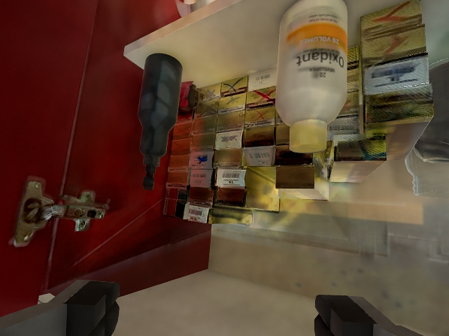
Compared with the jaws, is the white oxidant bottle at 311,59 on the left or the right? right
How much must you move, and which ways, to put your fingers on the yellow-brown box at 405,120 in cm? 16.8 to the right, 9.5 up, 12.3 forward
How far should the hand move laterally to line up with the dark grey spray bottle at 153,109 in cm? 8.5 to the left
